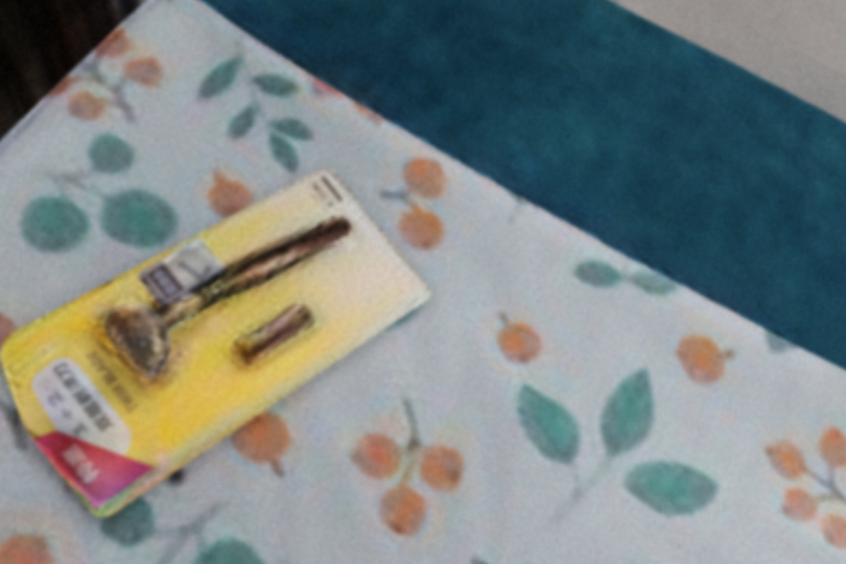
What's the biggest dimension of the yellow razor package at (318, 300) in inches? About 7.4 inches.
